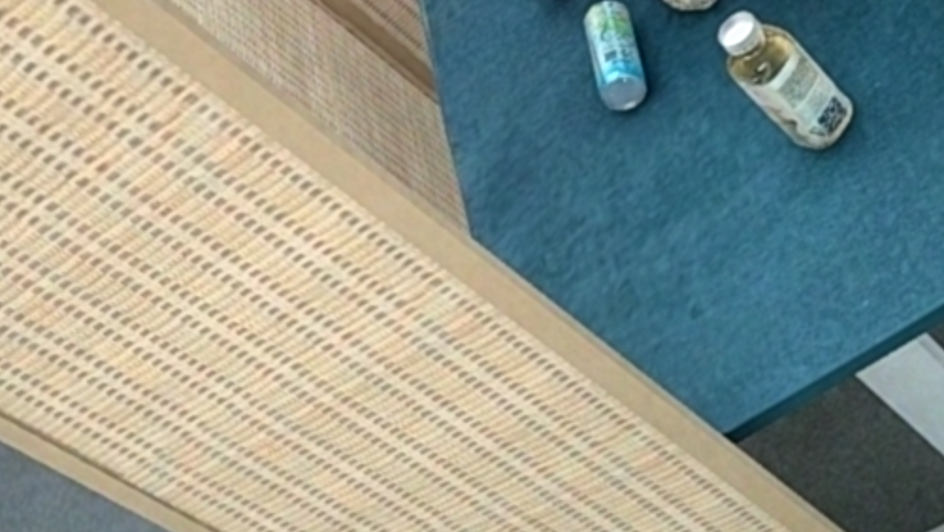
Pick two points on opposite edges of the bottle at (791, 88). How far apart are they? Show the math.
Real size: about 6.7 cm
Opposite edges: (766, 112), (815, 66)
Size in the image = sqrt((815 - 766)^2 + (112 - 66)^2) = 67 px
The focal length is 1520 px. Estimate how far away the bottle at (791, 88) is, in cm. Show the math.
Depth = focal length * real size / size in the image = 1520 * 6.7 / 67 = 152.0 cm
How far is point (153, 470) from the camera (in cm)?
150.1
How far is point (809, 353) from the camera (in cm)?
153.6
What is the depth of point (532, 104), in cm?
203.5
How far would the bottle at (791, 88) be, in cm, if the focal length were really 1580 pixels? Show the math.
Depth = focal length * real size / size in the image = 1580 * 6.7 / 67 = 158.0 cm
